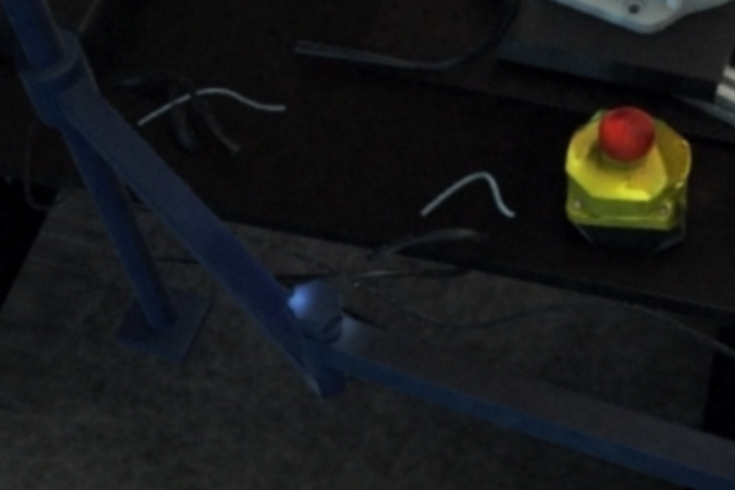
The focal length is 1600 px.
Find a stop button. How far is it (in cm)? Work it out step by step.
Position in the image: (618, 185)
Endpoints: (567, 176), (686, 183)
Size in the image = √((686 - 567)² + (183 - 176)²) = 119 px
Real size ≈ 8.1 cm
Depth = focal length × real size / size in the image = 1600 × 8.1 / 119 = 108.9 cm
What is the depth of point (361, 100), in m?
1.279
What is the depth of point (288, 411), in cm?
202.0
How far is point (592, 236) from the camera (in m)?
1.159
